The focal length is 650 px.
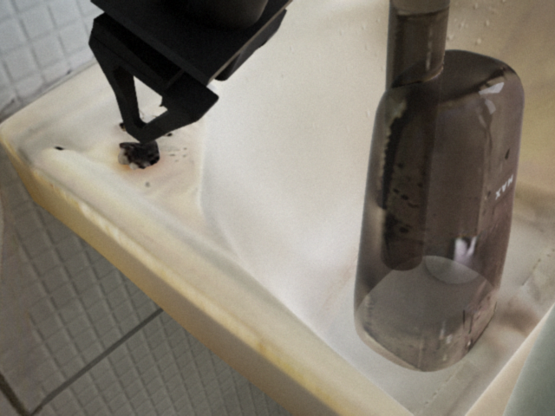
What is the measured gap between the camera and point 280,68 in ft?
1.87

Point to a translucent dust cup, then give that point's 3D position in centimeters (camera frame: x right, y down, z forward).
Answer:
(442, 103), at (9.3, -5.9, 36.3)

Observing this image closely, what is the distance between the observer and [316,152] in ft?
2.03

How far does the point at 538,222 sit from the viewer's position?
0.61 metres

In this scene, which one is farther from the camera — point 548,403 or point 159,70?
point 159,70

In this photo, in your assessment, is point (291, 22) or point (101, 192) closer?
point (101, 192)

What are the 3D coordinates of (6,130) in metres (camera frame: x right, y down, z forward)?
(-0.176, -0.051, 0.428)

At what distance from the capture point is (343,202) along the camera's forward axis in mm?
637

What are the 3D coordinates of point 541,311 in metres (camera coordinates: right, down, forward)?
(0.220, 0.087, 0.535)

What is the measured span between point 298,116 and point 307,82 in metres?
0.03

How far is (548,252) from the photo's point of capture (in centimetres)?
58.1

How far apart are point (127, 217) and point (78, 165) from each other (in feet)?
0.22

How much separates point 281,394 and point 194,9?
0.19 m

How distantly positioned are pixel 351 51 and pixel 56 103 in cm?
29.0

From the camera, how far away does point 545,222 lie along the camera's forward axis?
0.61 meters

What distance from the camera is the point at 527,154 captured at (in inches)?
25.45

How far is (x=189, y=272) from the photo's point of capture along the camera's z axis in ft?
1.12
